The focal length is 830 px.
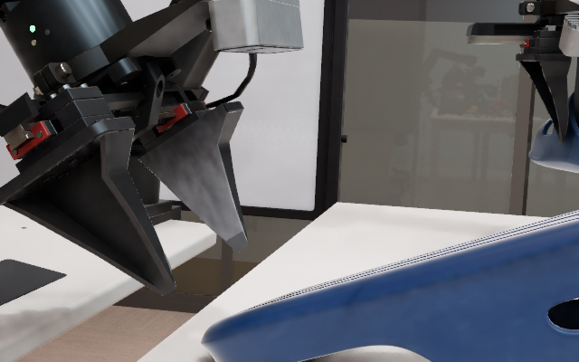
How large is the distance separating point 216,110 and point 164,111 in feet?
0.091

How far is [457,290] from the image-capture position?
332mm

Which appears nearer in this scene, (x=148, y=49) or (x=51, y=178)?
(x=51, y=178)

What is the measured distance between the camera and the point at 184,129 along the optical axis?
0.451m

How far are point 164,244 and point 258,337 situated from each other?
372 mm

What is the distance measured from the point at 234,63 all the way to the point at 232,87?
0.133ft

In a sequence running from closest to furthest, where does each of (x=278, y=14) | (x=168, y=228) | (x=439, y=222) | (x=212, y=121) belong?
(x=278, y=14) → (x=212, y=121) → (x=168, y=228) → (x=439, y=222)

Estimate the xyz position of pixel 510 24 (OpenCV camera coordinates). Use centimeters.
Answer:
(17.6, -12.4, 66.2)

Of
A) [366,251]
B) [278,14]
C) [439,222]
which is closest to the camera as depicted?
[278,14]

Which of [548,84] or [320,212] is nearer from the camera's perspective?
[548,84]

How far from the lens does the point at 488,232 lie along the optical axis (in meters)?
0.874

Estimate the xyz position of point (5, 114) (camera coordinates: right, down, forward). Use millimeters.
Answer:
(-110, -26, 323)

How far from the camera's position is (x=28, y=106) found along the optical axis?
1.045 feet

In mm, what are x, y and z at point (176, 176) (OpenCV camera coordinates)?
(-61, -2, 453)

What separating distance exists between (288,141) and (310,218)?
0.137 meters

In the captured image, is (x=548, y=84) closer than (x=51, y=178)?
No

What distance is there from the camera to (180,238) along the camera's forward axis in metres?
0.758

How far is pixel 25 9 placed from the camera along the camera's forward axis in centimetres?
37.9

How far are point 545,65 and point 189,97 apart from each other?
1.000 feet

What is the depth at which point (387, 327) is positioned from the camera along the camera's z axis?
34.5 centimetres

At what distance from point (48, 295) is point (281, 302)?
0.233 m

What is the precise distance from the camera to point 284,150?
4.674 ft

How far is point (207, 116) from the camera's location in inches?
17.55
